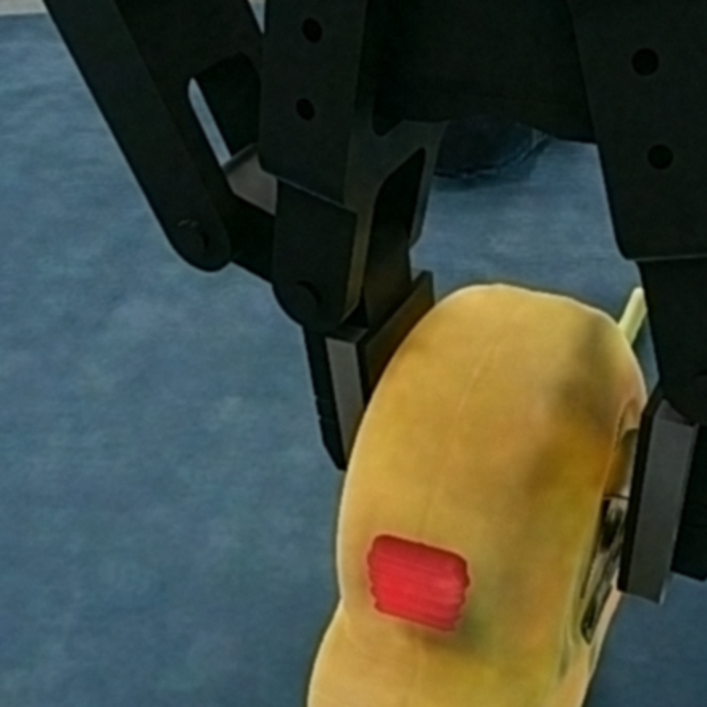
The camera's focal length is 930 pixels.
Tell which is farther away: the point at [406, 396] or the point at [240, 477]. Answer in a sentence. The point at [240, 477] lies farther out.
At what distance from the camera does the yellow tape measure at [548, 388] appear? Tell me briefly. Depth: 12.2 cm.
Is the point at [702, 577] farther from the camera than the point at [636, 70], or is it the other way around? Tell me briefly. The point at [702, 577].
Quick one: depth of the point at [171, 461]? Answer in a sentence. Its depth is about 26.0 cm.
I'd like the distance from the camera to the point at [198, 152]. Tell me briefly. About 13.1 cm from the camera.
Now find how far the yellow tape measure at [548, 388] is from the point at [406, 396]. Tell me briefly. Roughly 1.9 cm.
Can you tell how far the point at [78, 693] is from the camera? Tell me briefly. About 20.1 cm from the camera.
